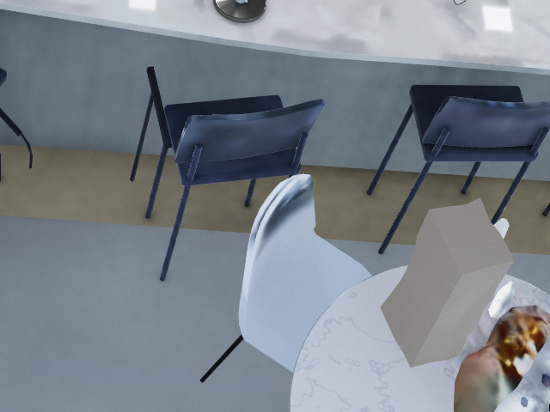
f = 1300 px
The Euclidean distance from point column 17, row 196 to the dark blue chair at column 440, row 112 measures 161 cm.
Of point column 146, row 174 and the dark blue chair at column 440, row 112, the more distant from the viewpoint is point column 146, row 174.
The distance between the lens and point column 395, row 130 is 496 cm.
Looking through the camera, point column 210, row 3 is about 427 cm away.
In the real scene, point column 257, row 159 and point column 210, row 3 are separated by 53 cm, point to point.
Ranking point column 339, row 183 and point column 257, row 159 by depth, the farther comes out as point column 339, row 183.
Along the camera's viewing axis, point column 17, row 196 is 480 cm out.
